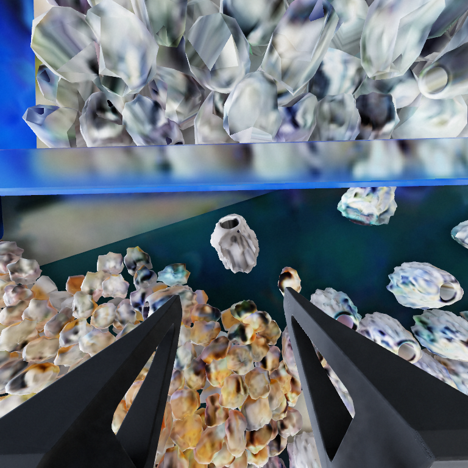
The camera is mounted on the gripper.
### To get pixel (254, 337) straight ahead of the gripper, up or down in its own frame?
down

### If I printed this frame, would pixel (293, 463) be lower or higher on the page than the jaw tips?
lower

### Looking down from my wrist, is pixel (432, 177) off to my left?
no

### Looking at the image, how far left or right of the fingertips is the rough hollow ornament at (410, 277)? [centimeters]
15.2 cm to the right

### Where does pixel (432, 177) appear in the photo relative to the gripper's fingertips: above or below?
above

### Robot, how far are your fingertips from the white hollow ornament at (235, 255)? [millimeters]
50 mm

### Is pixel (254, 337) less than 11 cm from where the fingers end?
yes

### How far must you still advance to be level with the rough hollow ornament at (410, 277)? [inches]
1.9 in

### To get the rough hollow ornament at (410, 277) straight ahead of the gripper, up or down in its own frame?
down

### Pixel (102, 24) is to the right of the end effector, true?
no

